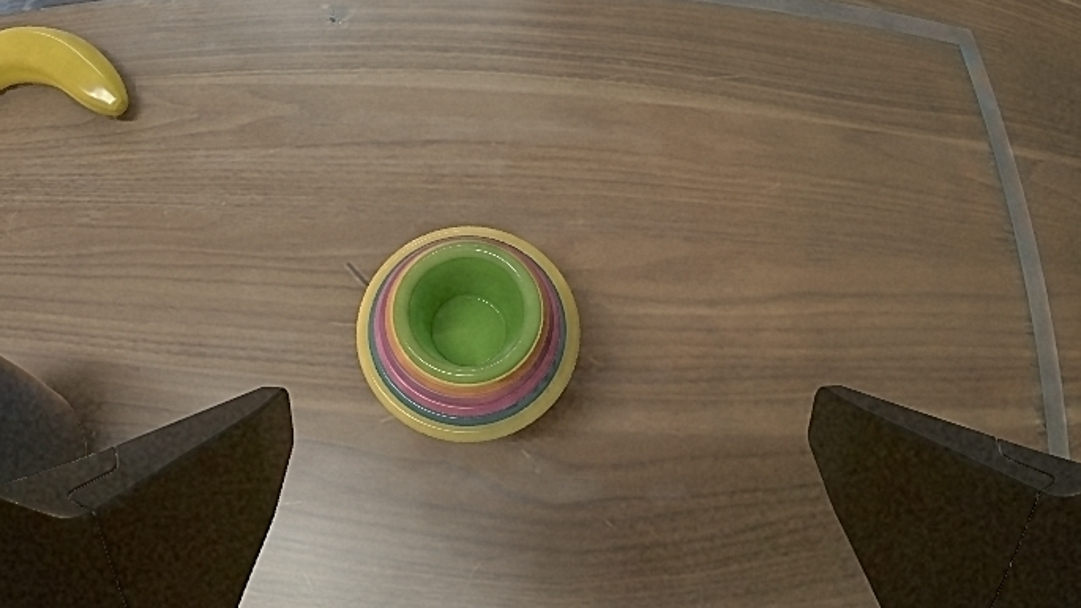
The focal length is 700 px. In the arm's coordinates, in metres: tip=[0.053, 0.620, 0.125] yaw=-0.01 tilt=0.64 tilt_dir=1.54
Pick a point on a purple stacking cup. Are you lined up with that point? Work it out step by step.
Purple stacking cup: at (450, 398)
Spot straight below the gripper: (514, 487)
Gap right in the image ≈ -0.024 m
Gap up in the image ≈ 0.028 m
Image right, in the arm's axes = (cos(yaw), sin(yaw)) = (cos(-0.01), sin(-0.01)) = (1.000, -0.010)
Image up, in the arm's axes = (-sin(yaw), cos(yaw)) = (0.010, 1.000)
Move = gap right * image right + gap up * image up = -0.024 * (1.000, -0.010) + 0.028 * (0.010, 1.000) = (-0.024, 0.028) m
New position = tip + move = (0.053, 0.620) + (-0.024, 0.028) = (0.029, 0.648) m
Distance to move = sqrt((-0.024)^2 + 0.028^2) = 0.037 m
Lined up (within 0.02 m)? 0.037 >= 0.02, so no
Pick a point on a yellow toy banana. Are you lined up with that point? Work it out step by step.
Yellow toy banana: at (48, 49)
Spot straight below the gripper: (514, 487)
Gap right in the image ≈ -0.276 m
Gap up in the image ≈ 0.226 m
Image right, in the arm's axes = (cos(yaw), sin(yaw)) = (cos(-0.01), sin(-0.01)) = (1.000, -0.010)
Image up, in the arm's axes = (-sin(yaw), cos(yaw)) = (0.010, 1.000)
Move = gap right * image right + gap up * image up = -0.276 * (1.000, -0.010) + 0.226 * (0.010, 1.000) = (-0.274, 0.229) m
New position = tip + move = (0.053, 0.620) + (-0.274, 0.229) = (-0.221, 0.849) m
Distance to move = sqrt((-0.274)^2 + 0.229^2) = 0.357 m
Lined up (within 0.02 m)? 0.357 >= 0.02, so no
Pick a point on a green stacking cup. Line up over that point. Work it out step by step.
Green stacking cup: at (477, 332)
Spot straight below the gripper: (514, 487)
Gap right in the image ≈ -0.016 m
Gap up in the image ≈ 0.057 m
Image right, in the arm's axes = (cos(yaw), sin(yaw)) = (cos(-0.01), sin(-0.01)) = (1.000, -0.010)
Image up, in the arm's axes = (-sin(yaw), cos(yaw)) = (0.010, 1.000)
Move = gap right * image right + gap up * image up = -0.016 * (1.000, -0.010) + 0.057 * (0.010, 1.000) = (-0.015, 0.057) m
New position = tip + move = (0.053, 0.620) + (-0.015, 0.057) = (0.038, 0.677) m
Distance to move = sqrt((-0.015)^2 + 0.057^2) = 0.059 m
Already lined up (within 0.02 m)? 0.059 >= 0.02, so no
